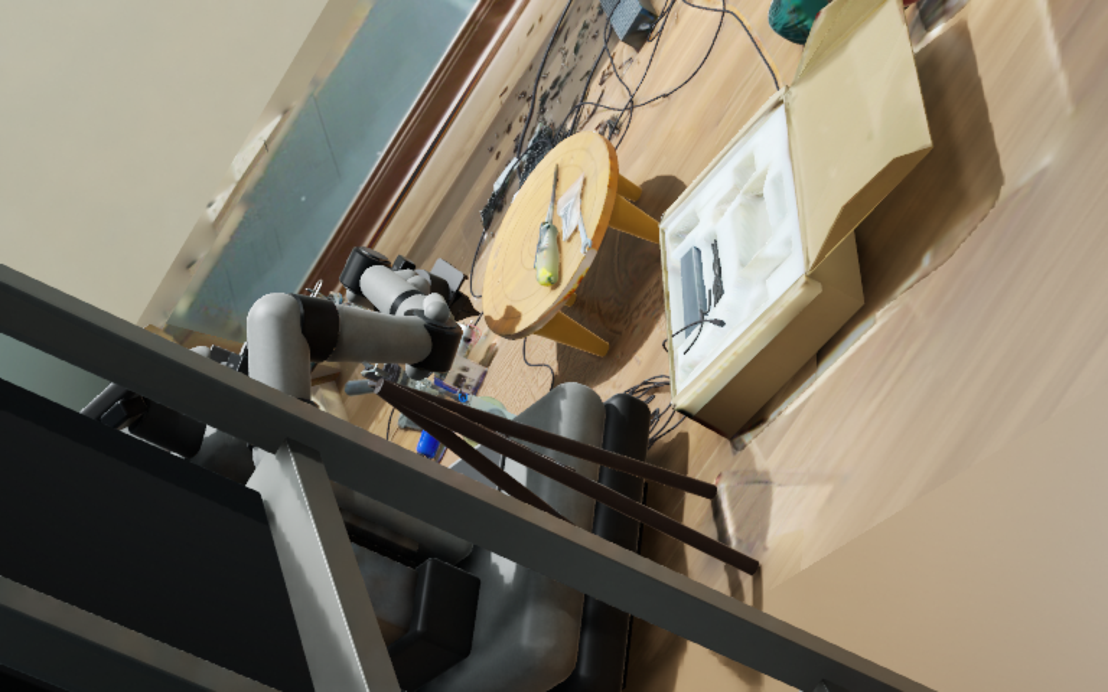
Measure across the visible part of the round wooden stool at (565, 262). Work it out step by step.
True size ≈ 29.3 cm
Edge pixels: (531, 334), (617, 159)
Apparent size = sqrt((617 - 531)^2 + (334 - 159)^2) = 195 px
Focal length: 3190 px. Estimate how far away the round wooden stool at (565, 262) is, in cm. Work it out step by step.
Depth = focal length * true size / apparent size = 3190 * 29.3 / 195 = 479.3 cm
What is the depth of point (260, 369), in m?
4.25
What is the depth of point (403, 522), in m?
4.40
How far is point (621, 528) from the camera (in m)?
4.40
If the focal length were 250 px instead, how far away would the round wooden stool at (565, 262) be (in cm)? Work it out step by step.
Depth = focal length * true size / apparent size = 250 * 29.3 / 195 = 37.6 cm
